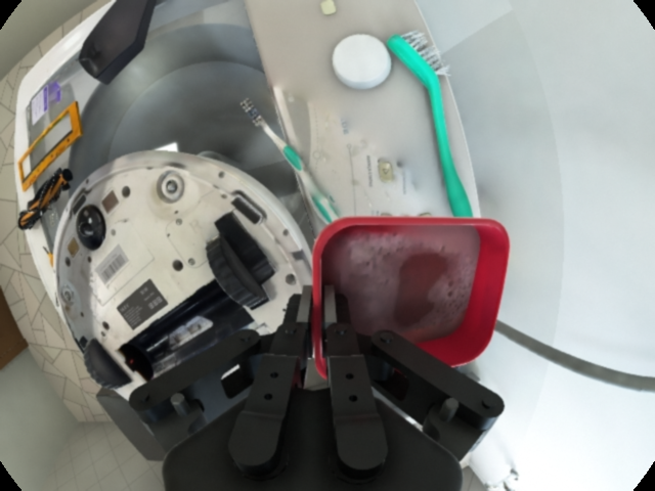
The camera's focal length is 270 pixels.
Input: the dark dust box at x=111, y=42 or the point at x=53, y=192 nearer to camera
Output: the dark dust box at x=111, y=42
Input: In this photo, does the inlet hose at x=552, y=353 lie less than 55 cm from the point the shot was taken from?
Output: yes
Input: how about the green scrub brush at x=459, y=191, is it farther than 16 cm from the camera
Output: yes
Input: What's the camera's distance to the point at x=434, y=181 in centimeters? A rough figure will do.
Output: about 28 cm
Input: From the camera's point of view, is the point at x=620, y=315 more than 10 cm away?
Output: yes
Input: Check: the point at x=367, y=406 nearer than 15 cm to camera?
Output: yes
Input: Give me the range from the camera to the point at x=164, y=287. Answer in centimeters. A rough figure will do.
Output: about 23 cm
